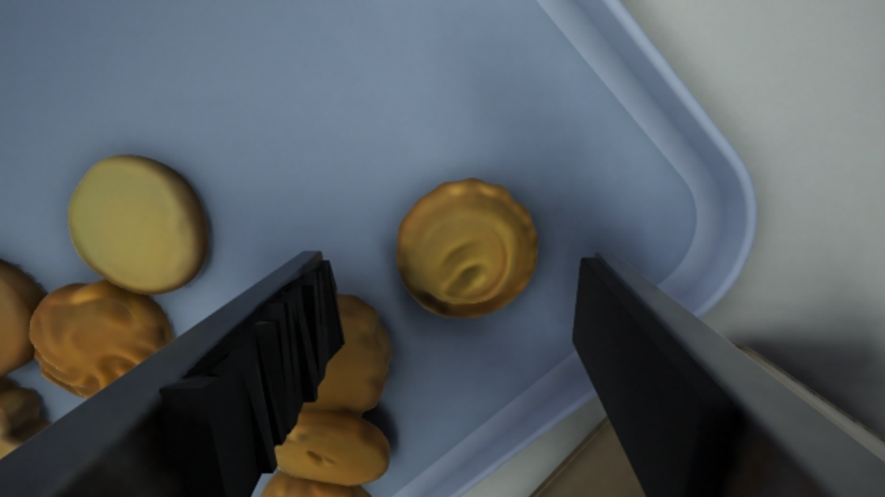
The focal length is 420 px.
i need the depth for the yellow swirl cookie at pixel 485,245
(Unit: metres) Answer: Estimated at 0.113 m.
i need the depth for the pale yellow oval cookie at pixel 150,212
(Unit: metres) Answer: Estimated at 0.119 m.
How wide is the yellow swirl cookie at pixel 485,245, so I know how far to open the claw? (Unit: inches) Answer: Best guess: 1.6 in.
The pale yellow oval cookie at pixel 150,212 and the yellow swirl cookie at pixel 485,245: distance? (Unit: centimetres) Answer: Straight line: 9.4 cm.
